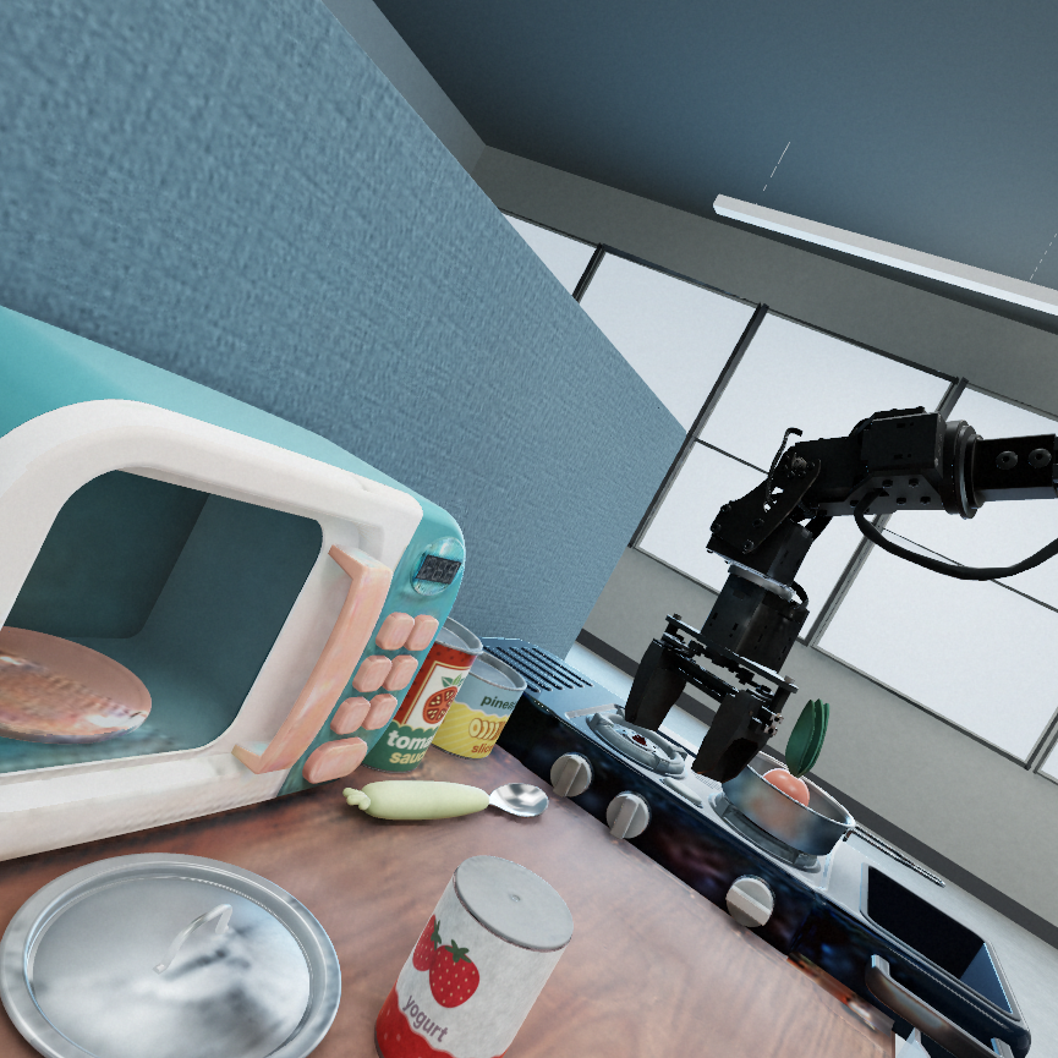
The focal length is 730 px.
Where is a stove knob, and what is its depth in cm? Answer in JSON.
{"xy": [751, 895], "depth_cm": 45.5}
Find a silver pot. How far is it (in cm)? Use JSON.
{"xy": [811, 834], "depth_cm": 48.4}
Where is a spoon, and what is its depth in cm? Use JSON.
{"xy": [437, 801], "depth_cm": 38.2}
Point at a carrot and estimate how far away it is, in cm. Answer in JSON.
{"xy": [802, 740], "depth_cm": 50.3}
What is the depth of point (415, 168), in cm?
36.4
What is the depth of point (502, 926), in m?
0.226
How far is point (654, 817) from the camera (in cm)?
49.1
